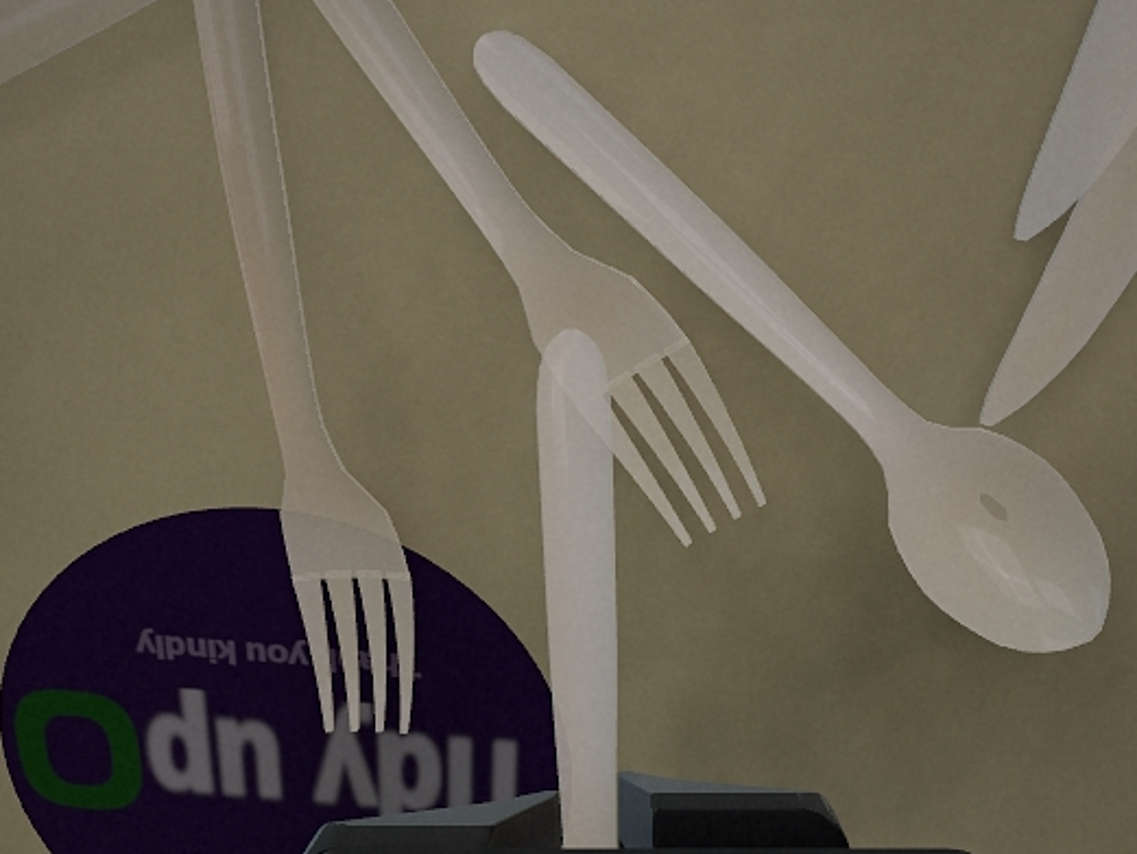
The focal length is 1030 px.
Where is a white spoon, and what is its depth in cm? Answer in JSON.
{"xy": [566, 485], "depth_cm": 15.1}
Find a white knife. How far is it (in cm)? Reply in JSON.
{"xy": [1111, 36], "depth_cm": 15.7}
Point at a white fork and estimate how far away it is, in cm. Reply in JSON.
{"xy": [236, 81], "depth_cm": 16.2}
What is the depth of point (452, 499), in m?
0.192
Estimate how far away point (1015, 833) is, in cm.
21.3
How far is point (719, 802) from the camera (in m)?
0.105
